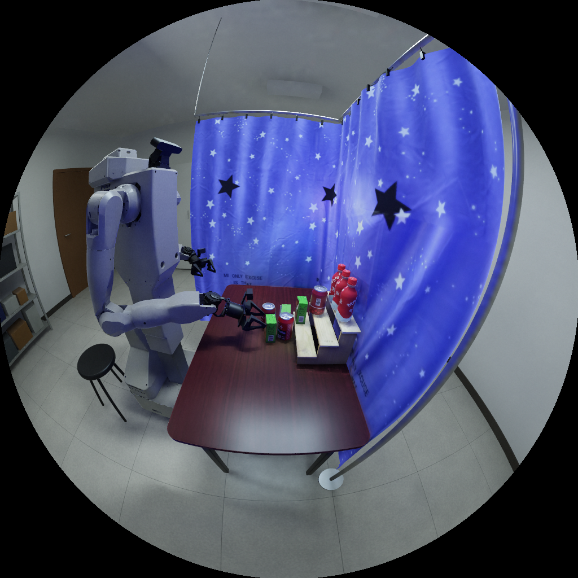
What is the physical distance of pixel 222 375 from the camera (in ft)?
2.061

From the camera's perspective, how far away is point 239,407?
0.525 meters

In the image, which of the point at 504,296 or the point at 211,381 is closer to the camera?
the point at 211,381

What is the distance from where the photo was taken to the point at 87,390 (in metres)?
0.896

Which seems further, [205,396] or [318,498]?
[318,498]

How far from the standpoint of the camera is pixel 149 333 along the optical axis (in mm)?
824

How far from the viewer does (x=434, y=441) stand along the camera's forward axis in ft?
2.921

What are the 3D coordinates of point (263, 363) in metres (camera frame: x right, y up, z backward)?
(-0.096, -0.278, -0.706)

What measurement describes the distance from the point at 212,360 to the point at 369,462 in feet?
3.808

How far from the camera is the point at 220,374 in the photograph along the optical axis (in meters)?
0.631

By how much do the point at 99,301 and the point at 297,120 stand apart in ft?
4.119

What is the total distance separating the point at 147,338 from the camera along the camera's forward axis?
2.799 ft

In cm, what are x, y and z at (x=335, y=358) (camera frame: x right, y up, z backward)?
(17.5, -26.2, -71.5)

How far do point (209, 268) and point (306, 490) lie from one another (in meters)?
1.411

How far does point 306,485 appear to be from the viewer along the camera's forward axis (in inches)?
29.18

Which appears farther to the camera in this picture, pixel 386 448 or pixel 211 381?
pixel 386 448

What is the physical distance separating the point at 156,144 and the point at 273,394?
0.954 meters
